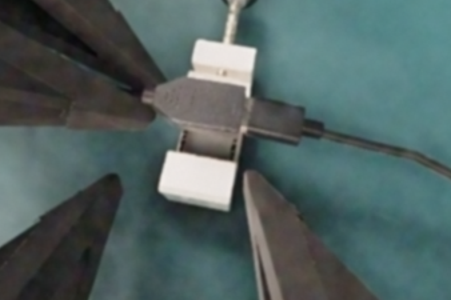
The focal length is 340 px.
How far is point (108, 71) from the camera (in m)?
0.122
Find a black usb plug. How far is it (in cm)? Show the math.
Position in the image: (279, 114)
Edges: (243, 114), (323, 131)
Span in the image = √((323 - 243)² + (131 - 114)²) = 82 px
Physical span ≈ 2.7 cm
Distance from the camera = focal length × physical span / span in the image = 340 × 2.7 / 82 = 11.2 cm
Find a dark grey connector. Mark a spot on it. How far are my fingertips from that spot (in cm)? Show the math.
Where the fingertips would meet: at (180, 185), depth ≈ 11.9 cm
Dark grey connector: at (174, 106), depth ≈ 11.3 cm
Forward = object depth - fingertip depth = 11.3 - 11.9 = -0.6 cm
Right of the fingertips ≈ -0.2 cm
Down from the fingertips ≈ -2.7 cm
Total distance = √(forward² + right² + down²) = √((-0.6)² + (-0.2)² + (-2.7)²) = 2.8 cm
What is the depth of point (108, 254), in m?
0.131
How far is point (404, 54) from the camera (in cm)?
16.4
